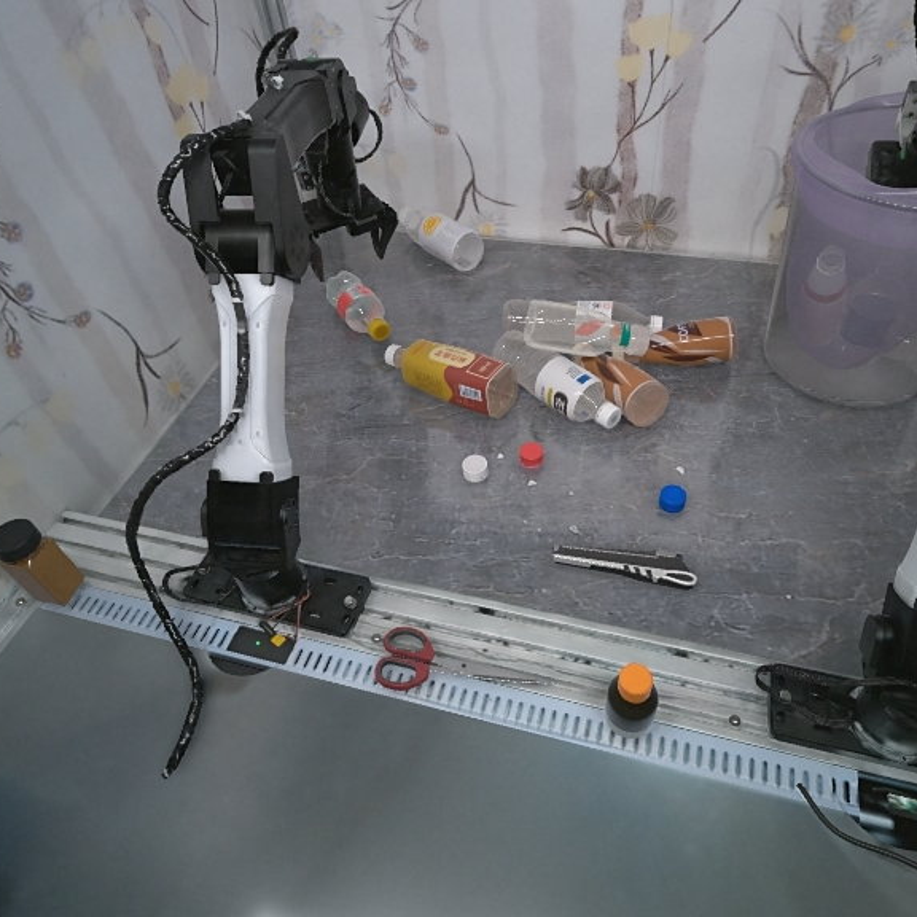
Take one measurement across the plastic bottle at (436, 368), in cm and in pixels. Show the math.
Physical size ~ 18.8 cm
Edges: (393, 354), (517, 396)
Apparent size = sqrt((517 - 393)**2 + (396 - 354)**2) = 131 px
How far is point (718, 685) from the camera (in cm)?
66.4
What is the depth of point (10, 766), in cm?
65.2
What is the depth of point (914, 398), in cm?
90.2
